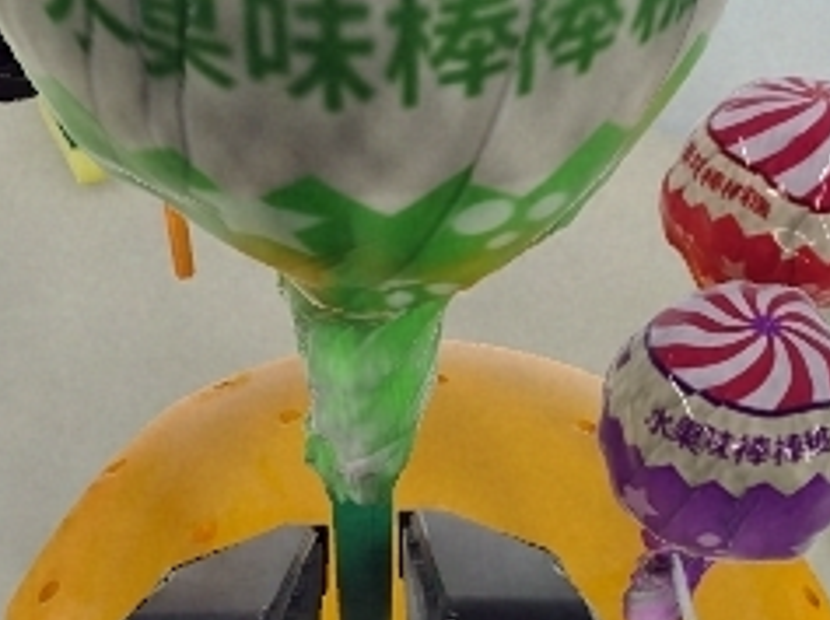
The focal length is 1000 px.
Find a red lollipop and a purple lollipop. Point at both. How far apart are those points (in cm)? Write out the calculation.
Red lollipop: at (740, 190), depth ≈ 10.8 cm
Purple lollipop: at (712, 383), depth ≈ 8.9 cm
Gap across the image ≈ 2.3 cm
Depth gap = 10.8 - 8.9 = 1.9 cm
Distance = √(gap across the image² + depth gap²) = √(2.3² + 1.9²) = 3.0 cm
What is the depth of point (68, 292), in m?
0.553
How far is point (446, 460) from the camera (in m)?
0.168
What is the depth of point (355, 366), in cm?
4.7
